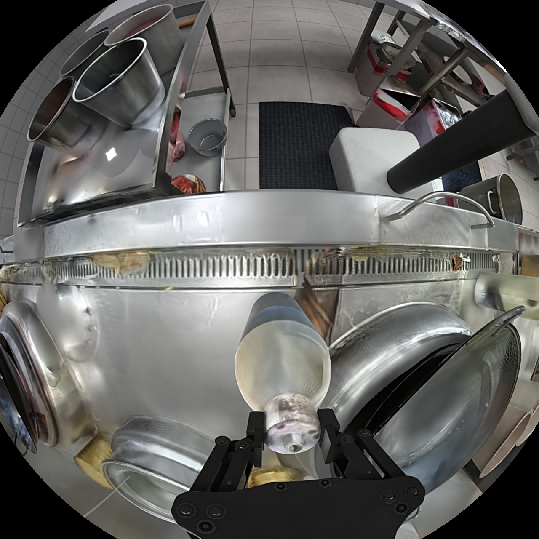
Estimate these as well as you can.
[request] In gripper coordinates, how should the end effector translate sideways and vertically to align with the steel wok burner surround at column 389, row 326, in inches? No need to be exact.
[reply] right: 8 and down: 1
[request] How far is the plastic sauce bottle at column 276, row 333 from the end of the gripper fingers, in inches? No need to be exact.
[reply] 3
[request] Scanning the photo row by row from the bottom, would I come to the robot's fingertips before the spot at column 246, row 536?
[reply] no
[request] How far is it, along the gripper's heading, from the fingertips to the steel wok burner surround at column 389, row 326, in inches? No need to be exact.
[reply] 9
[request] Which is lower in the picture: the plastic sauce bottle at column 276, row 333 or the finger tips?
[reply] the finger tips
